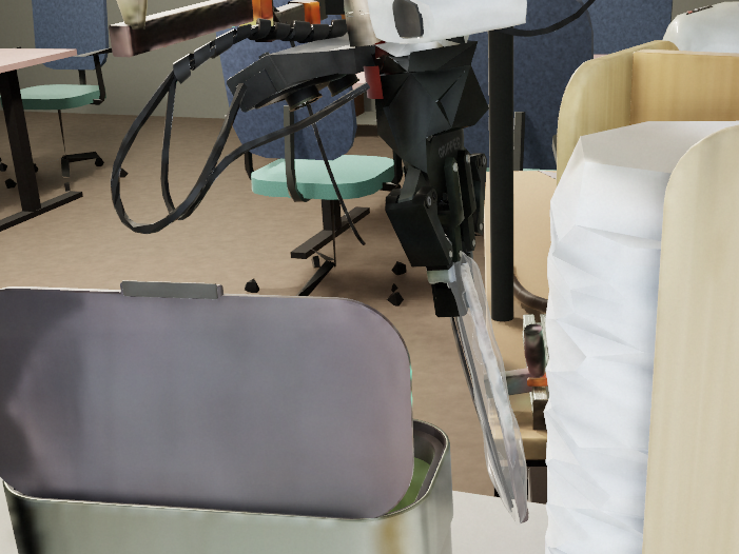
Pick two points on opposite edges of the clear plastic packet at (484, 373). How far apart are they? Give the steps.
Physical size ≈ 19.4 cm
Edge pixels: (456, 262), (522, 523)
Size in pixels = √((522 − 456)² + (523 − 262)²) = 269 px
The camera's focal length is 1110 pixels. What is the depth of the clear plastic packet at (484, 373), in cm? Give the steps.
Depth = focal length × physical size ÷ size in pixels = 1110 × 19.4 ÷ 269 = 80.1 cm
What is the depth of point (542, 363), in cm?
124.2
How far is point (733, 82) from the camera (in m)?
0.366
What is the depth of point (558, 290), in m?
0.337
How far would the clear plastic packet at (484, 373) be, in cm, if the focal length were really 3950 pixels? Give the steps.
Depth = focal length × physical size ÷ size in pixels = 3950 × 19.4 ÷ 269 = 284.9 cm
